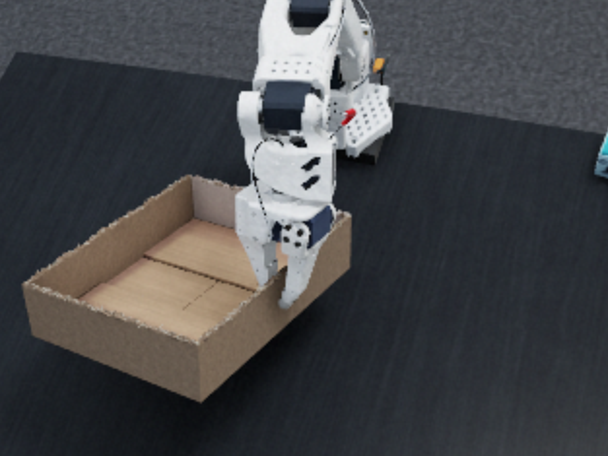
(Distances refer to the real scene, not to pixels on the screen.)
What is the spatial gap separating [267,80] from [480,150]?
14.45 inches

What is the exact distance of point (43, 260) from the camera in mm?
1052

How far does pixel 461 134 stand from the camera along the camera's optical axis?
3.661 feet

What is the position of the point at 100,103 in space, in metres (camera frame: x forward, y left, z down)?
(1.174, 0.218, -0.133)

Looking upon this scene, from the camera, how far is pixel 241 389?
957 millimetres

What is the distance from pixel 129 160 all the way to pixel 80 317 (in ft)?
1.08

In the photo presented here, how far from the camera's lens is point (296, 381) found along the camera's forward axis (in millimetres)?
959

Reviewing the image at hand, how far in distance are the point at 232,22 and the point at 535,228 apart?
978 mm

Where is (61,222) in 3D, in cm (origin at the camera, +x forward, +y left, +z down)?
(108.0, 24.0, -0.6)

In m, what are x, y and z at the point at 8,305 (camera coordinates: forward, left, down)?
(1.023, 0.278, 0.073)

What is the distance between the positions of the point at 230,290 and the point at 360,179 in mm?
227

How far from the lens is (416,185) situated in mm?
1081

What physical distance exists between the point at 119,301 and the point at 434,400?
276 millimetres

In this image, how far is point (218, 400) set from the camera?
3.121 feet

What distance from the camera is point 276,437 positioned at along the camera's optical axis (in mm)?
928

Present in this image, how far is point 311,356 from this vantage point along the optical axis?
38.32 inches

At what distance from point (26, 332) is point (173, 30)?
989 mm

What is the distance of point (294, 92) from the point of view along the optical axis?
784mm
